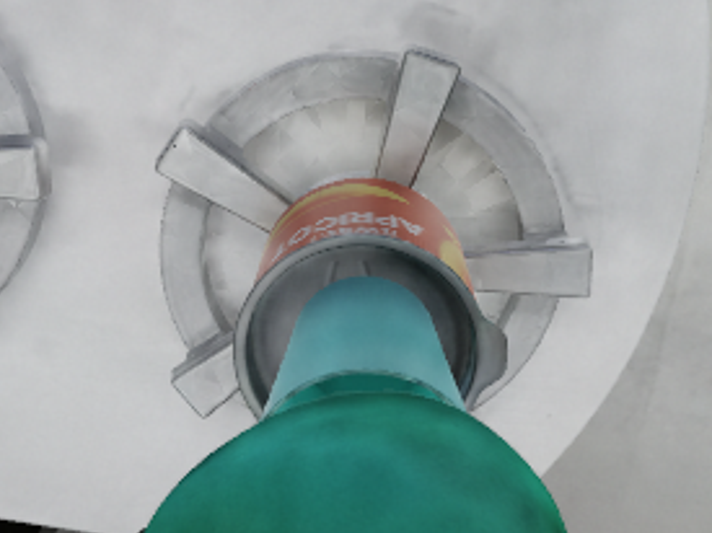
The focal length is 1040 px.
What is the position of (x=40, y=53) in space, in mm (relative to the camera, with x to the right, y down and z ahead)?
(-99, -67, 323)

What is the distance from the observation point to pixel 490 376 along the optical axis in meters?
0.270

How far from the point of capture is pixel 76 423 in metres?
0.368

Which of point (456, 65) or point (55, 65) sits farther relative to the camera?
point (55, 65)

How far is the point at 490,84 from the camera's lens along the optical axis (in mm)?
326

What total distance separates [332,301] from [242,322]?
2.6 cm

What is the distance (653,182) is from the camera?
337 millimetres

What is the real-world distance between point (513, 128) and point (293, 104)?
0.224 feet

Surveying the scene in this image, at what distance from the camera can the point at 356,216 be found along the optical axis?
27.4 centimetres

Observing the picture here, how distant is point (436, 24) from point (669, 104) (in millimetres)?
79

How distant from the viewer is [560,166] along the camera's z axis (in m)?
0.335

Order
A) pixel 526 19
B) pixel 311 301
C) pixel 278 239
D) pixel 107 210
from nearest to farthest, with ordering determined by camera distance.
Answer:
pixel 311 301, pixel 278 239, pixel 526 19, pixel 107 210

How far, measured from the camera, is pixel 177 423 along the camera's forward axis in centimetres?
36.7

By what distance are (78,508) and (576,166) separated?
0.212m

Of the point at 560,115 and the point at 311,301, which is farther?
the point at 560,115

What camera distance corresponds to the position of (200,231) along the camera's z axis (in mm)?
331

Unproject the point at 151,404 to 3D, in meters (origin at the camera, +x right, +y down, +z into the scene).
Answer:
(-0.071, 0.048, 0.365)
